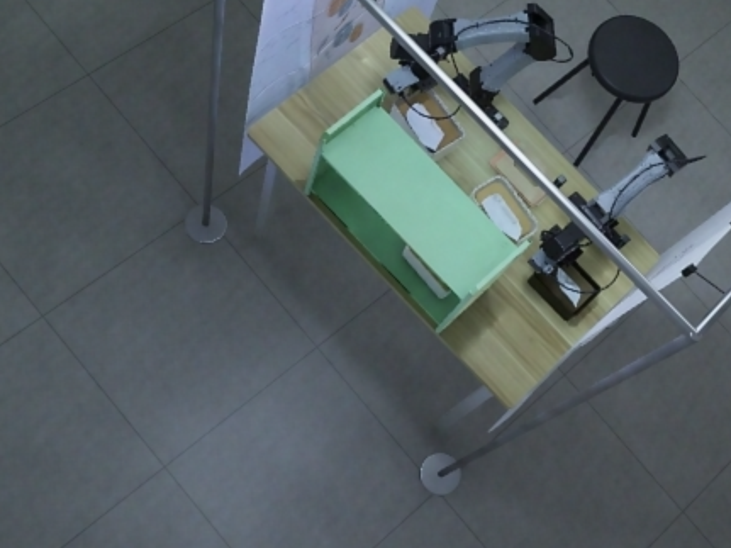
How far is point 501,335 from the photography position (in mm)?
2588

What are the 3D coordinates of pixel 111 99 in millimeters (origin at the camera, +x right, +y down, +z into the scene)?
(-848, -584, 3414)

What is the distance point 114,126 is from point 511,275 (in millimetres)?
1507

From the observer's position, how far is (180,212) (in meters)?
3.328

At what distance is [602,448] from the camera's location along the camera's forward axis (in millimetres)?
3317

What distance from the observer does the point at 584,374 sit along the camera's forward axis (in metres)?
3.390

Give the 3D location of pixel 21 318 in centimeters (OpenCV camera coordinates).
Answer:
(-105.1, 13.5, 313.5)

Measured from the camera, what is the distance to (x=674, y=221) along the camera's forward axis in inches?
143.38

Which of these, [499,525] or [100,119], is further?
[100,119]

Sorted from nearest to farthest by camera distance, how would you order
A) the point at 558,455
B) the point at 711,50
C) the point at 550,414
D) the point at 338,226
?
the point at 550,414
the point at 338,226
the point at 558,455
the point at 711,50

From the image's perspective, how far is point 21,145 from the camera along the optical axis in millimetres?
3310

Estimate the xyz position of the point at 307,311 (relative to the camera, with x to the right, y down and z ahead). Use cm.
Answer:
(-18.8, 12.2, 329.5)

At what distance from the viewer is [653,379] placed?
3.428 m

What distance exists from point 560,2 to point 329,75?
4.917 feet

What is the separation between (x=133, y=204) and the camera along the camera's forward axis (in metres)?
3.310

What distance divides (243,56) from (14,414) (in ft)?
4.669

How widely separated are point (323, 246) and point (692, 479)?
1479 mm

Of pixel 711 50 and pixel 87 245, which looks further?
pixel 711 50

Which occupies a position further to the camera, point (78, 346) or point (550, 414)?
point (78, 346)

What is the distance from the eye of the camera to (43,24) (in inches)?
136.12

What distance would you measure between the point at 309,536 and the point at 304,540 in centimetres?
1.8

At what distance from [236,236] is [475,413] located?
3.212 feet

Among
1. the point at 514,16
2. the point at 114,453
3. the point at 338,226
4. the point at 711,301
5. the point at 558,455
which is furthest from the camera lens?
the point at 711,301
